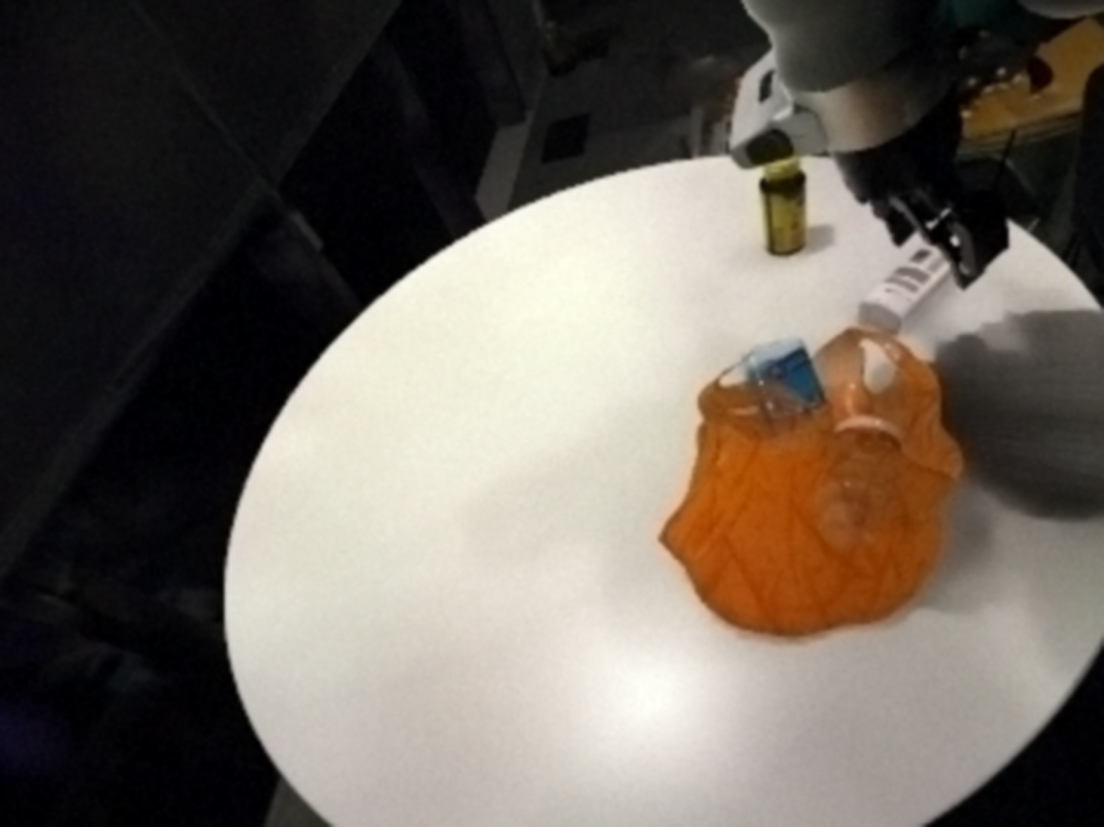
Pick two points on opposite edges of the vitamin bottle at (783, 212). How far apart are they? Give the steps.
Actual size ≈ 8.6 cm
Endpoints: (781, 178), (787, 257)
Apparent size = sqrt((787 - 781)^2 + (257 - 178)^2) = 79 px
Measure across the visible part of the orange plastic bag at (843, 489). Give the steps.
Actual size ≈ 18.3 cm
Endpoints: (698, 449), (940, 517)
Apparent size = sqrt((940 - 698)^2 + (517 - 449)^2) = 251 px
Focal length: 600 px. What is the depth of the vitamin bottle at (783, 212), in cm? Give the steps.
Distance from the camera = focal length * actual size / apparent size = 600 * 8.6 / 79 = 65.3 cm
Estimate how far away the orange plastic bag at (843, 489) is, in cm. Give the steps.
Distance from the camera = focal length * actual size / apparent size = 600 * 18.3 / 251 = 43.7 cm
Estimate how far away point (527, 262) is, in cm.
82.4
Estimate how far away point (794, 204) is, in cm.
64.1
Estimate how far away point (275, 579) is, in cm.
59.7
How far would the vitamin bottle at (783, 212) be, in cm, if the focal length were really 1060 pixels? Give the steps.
Distance from the camera = focal length * actual size / apparent size = 1060 * 8.6 / 79 = 115.4 cm
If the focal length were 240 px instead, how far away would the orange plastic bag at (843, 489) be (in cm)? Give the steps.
Distance from the camera = focal length * actual size / apparent size = 240 * 18.3 / 251 = 17.5 cm
